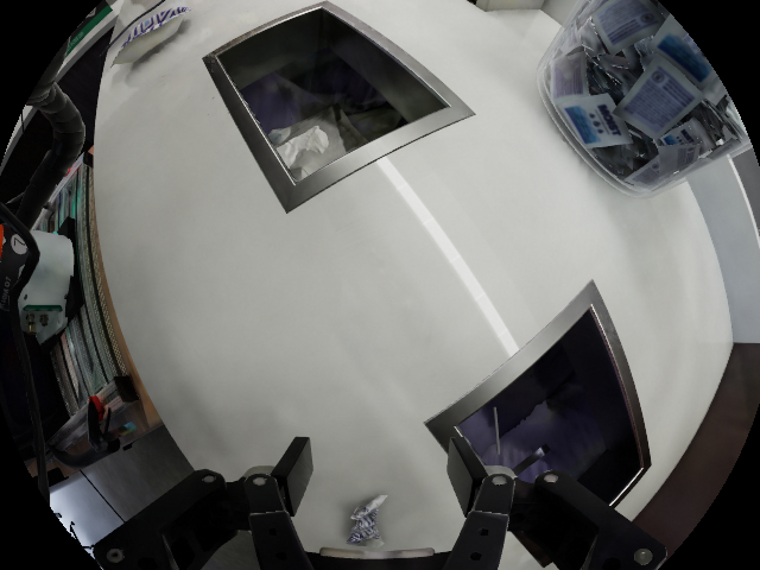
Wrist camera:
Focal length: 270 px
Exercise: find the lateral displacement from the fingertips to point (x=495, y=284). 0.085 m right.
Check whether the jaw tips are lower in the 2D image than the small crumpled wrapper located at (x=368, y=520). No.
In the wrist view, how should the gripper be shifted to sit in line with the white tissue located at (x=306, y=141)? 0.117 m left; 0.328 m up.
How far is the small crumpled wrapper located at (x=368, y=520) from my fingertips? 0.099 m.
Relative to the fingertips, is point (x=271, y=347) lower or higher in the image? Higher.
